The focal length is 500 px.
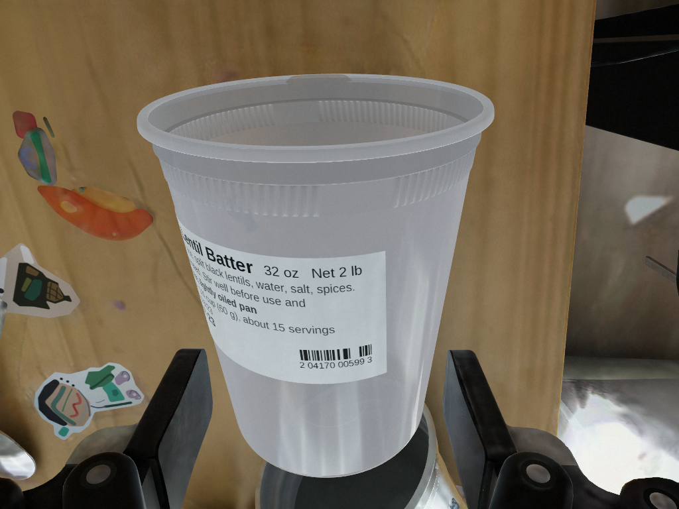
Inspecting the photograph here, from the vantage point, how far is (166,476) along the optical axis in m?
0.101

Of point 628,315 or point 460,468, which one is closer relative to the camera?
point 460,468

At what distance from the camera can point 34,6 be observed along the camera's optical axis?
0.205 m

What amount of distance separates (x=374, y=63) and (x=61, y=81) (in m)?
0.137

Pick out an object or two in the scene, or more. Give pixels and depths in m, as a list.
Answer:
- translucent cup (350, 245): 0.137 m

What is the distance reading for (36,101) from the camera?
21.9cm

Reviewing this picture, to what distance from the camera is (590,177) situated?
3.941 ft

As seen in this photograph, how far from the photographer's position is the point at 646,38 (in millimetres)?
687

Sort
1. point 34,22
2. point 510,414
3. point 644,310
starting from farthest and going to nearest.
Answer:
1. point 644,310
2. point 510,414
3. point 34,22

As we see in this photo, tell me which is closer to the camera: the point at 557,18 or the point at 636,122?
the point at 557,18

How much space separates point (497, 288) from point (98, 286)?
20.7 centimetres

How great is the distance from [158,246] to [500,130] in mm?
174

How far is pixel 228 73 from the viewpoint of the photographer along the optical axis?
0.217 m

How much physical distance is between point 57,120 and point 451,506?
258 mm

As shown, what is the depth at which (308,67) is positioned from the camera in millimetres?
217

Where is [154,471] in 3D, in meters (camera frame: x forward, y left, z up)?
(0.099, 0.037, -0.043)

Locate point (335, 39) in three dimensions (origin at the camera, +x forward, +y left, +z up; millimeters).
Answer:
(213, 2, 93)

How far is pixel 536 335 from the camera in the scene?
0.272 meters
